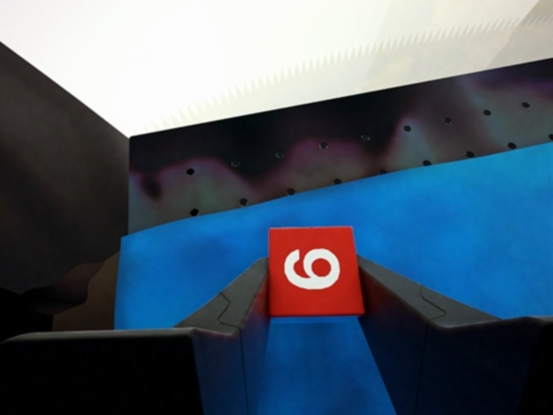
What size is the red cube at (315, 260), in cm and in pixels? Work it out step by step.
Actual size ≈ 3.4 cm
Opposite edges: (315, 226), (316, 323)
Size in pixels = √((316 − 315)² + (323 − 226)²) = 97 px
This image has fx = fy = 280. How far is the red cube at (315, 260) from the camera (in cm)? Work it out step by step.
Depth = focal length × actual size ÷ size in pixels = 280 × 3.4 ÷ 97 = 9.8 cm
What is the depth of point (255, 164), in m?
0.182
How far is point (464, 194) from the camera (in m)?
0.165
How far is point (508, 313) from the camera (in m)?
0.136
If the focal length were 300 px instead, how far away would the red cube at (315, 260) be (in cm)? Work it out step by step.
Depth = focal length × actual size ÷ size in pixels = 300 × 3.4 ÷ 97 = 10.5 cm
